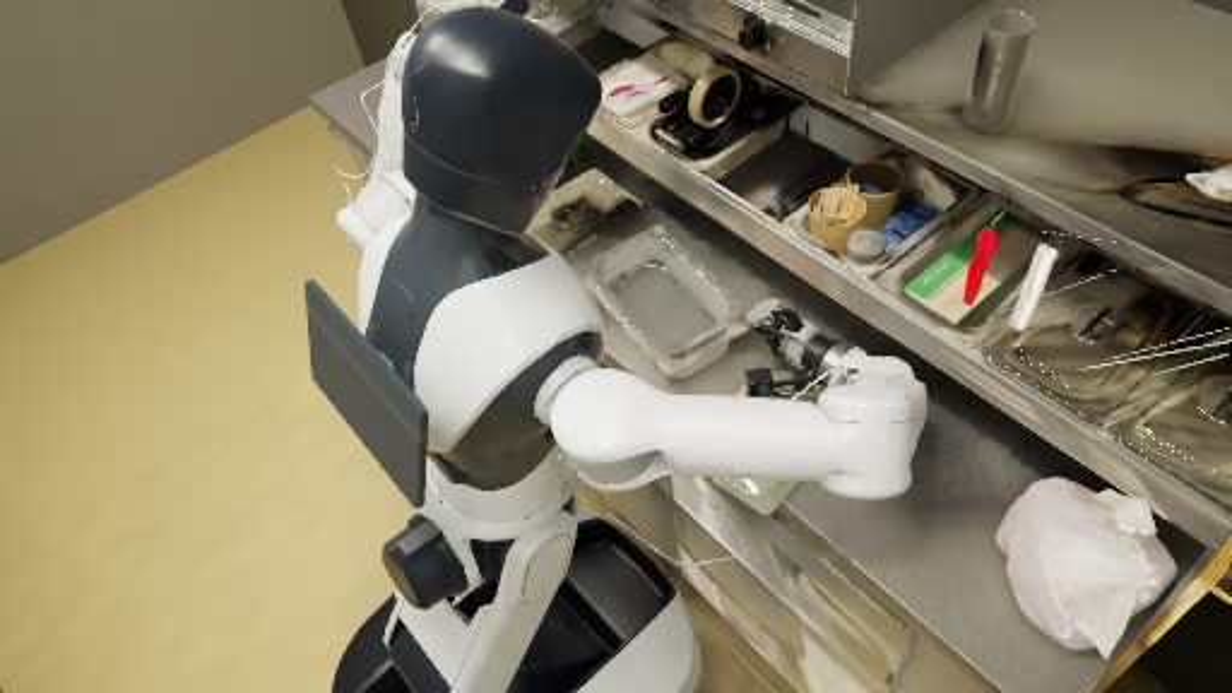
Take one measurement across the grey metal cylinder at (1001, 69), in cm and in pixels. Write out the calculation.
Actual span ≈ 4.8 cm
Edge pixels: (974, 63), (1020, 74)
Apparent span = √((1020 - 974)² + (74 - 63)²) = 47 px
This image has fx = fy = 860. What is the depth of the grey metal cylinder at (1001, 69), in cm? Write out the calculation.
Distance = focal length × actual span / apparent span = 860 × 4.8 / 47 = 87.8 cm
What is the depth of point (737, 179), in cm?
174.6
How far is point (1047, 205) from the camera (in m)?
0.90
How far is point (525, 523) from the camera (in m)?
1.30
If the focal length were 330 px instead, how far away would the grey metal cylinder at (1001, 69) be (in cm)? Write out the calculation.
Distance = focal length × actual span / apparent span = 330 × 4.8 / 47 = 33.7 cm
